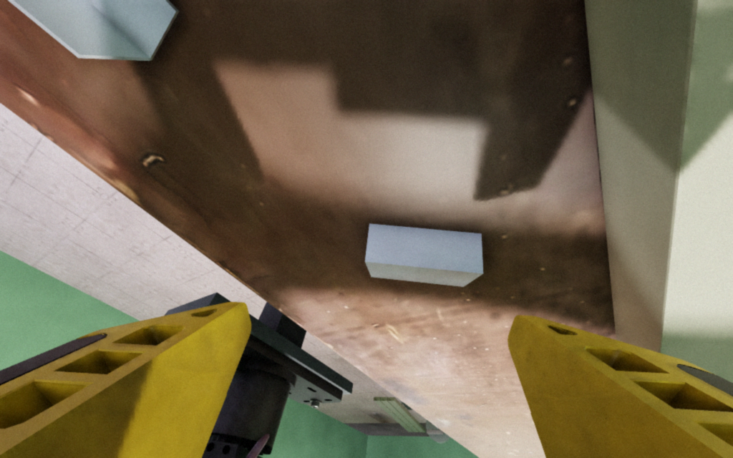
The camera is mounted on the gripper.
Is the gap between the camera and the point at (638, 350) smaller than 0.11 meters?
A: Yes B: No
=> A
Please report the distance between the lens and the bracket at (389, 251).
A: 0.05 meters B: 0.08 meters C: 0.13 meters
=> C
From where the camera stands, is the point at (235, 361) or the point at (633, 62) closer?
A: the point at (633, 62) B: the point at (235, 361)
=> A
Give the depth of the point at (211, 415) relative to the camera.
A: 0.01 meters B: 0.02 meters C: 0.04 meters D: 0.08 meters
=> D
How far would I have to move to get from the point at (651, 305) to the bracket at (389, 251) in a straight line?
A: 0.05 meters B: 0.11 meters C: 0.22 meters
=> B
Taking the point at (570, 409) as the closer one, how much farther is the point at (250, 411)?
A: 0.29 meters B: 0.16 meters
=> B
